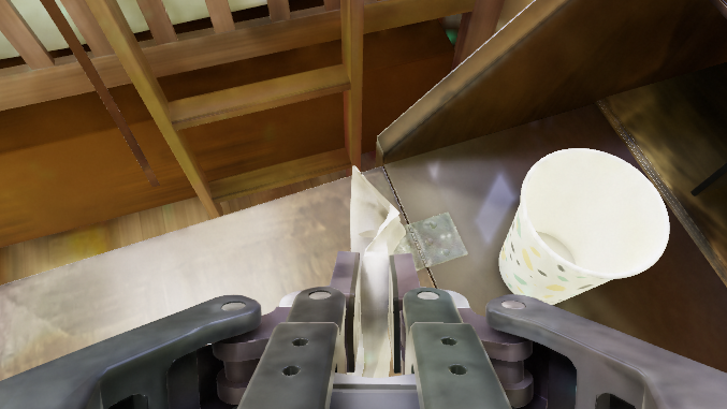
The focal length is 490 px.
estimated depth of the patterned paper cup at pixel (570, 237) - 15.1 inches
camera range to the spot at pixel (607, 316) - 14.7 inches
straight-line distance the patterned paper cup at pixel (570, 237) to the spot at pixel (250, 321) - 13.3 inches
